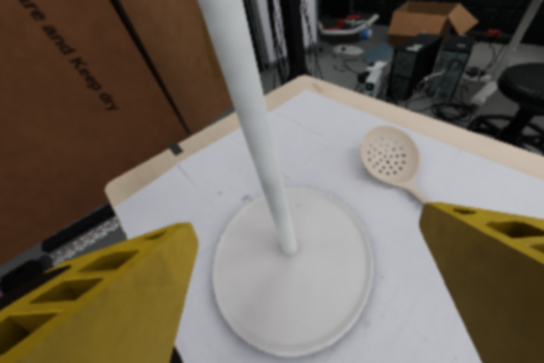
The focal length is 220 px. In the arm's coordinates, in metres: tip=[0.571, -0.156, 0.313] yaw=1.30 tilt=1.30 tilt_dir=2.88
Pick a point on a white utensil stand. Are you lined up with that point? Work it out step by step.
White utensil stand: at (281, 307)
Where the gripper would land if lowered straight down: (318, 321)
Error right in the image ≈ -0.041 m
Error up in the image ≈ 0.016 m
Image right, in the arm's axes = (cos(yaw), sin(yaw)) = (cos(1.30), sin(1.30)) = (0.267, 0.964)
Image up, in the arm's axes = (-sin(yaw), cos(yaw)) = (-0.964, 0.267)
Move = error right × image right + error up × image up = -0.041 × (0.267, 0.964) + 0.016 × (-0.964, 0.267) = (-0.026, -0.035) m
New position = tip + move = (0.571, -0.156) + (-0.026, -0.035) = (0.545, -0.191) m
Length of the move = √((-0.026)² + (-0.035)²) = 0.044 m
Lined up (within 0.02 m)? 0.044 ≥ 0.02, so no
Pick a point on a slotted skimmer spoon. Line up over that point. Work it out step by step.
Slotted skimmer spoon: at (408, 176)
Where the gripper would land if lowered straight down: (318, 321)
Error right in the image ≈ 0.172 m
Error up in the image ≈ 0.188 m
Image right, in the arm's axes = (cos(yaw), sin(yaw)) = (cos(1.30), sin(1.30)) = (0.267, 0.964)
Image up, in the arm's axes = (-sin(yaw), cos(yaw)) = (-0.964, 0.267)
Move = error right × image right + error up × image up = 0.172 × (0.267, 0.964) + 0.188 × (-0.964, 0.267) = (-0.135, 0.216) m
New position = tip + move = (0.571, -0.156) + (-0.135, 0.216) = (0.436, 0.060) m
Length of the move = √((-0.135)² + 0.216²) = 0.255 m
Already lined up (within 0.02 m)? 0.255 ≥ 0.02, so no
